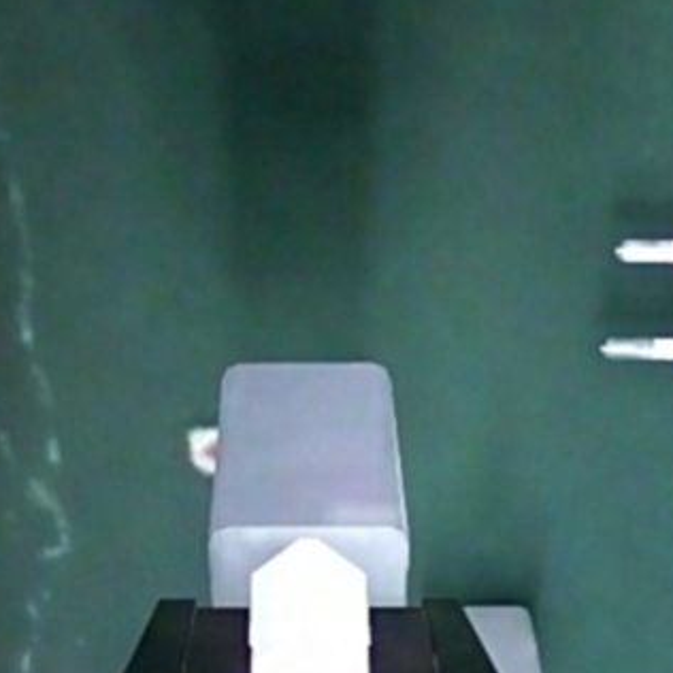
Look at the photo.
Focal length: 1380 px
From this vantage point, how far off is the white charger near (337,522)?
The white charger near (337,522) has a depth from the camera of 16.9 cm.
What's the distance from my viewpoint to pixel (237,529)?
From the viewpoint of this photo, pixel (237,529) is 16.8 cm away.
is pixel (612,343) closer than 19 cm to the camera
No
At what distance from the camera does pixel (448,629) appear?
The estimated depth of pixel (448,629) from the camera is 16.1 cm.
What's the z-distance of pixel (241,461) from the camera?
The range from the camera to pixel (241,461) is 18.1 cm.
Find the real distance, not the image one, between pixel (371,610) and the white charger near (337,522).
From pixel (371,610) to the white charger near (337,522) it is 1.2 cm.
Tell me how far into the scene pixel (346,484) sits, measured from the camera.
Pixel (346,484) lies at roughly 17.6 cm from the camera.
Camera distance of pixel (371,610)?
The camera sees pixel (371,610) at a depth of 17.0 cm.
